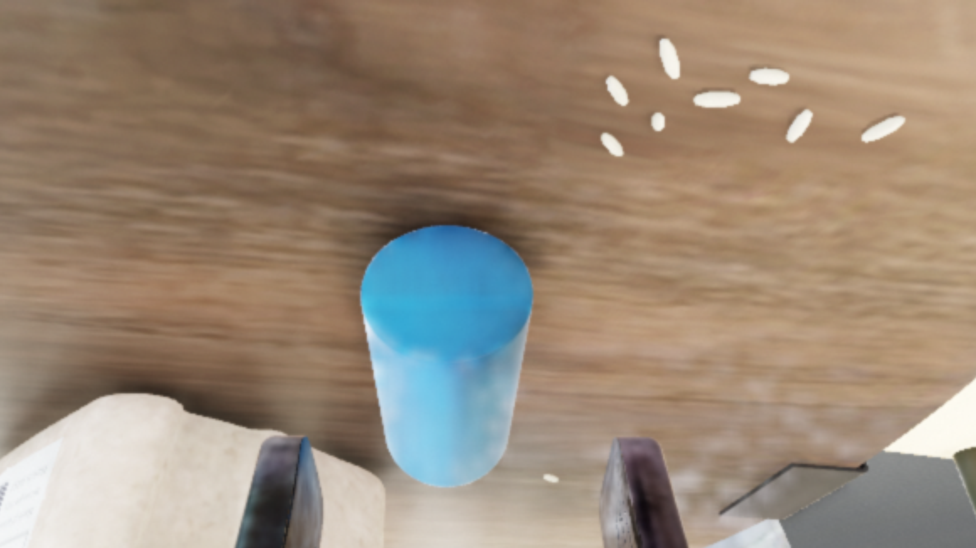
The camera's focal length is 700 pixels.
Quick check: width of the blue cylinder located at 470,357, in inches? 1.1 inches
